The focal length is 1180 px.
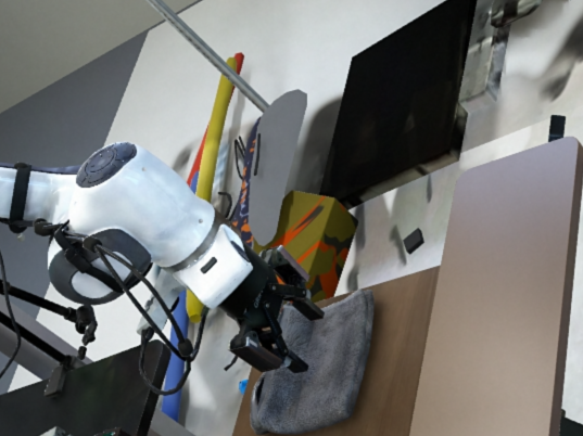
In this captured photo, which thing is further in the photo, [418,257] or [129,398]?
[418,257]

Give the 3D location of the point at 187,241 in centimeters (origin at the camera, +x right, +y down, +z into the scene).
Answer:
(-11.0, 2.5, 124.8)

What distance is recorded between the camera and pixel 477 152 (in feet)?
8.829

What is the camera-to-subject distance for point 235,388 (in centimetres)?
276.3

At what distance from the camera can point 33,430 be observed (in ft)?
5.498

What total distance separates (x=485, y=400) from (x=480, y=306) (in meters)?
0.110

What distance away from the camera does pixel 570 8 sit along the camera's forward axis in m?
2.786

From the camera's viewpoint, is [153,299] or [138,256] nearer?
[138,256]

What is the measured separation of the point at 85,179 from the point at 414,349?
421mm

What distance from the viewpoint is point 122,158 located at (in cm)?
120.9

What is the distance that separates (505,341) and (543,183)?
7.26 inches

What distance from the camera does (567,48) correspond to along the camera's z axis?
270.1cm

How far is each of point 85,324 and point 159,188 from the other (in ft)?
1.700

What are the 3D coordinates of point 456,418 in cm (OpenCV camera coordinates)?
(14.8, 17.9, 105.5)

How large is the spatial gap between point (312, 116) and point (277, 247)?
6.345ft

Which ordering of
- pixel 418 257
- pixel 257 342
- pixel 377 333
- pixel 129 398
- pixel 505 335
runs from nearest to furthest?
pixel 505 335 < pixel 257 342 < pixel 377 333 < pixel 129 398 < pixel 418 257

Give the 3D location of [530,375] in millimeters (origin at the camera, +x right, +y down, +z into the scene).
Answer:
(209, 138, 1029)

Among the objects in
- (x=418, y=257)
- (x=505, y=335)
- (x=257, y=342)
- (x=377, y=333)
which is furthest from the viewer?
(x=418, y=257)

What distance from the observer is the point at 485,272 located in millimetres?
1146

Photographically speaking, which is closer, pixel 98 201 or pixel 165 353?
pixel 98 201

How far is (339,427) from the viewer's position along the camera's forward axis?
135.1cm

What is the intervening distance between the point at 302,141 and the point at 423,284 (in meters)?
1.861

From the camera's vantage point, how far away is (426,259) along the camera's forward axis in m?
2.582
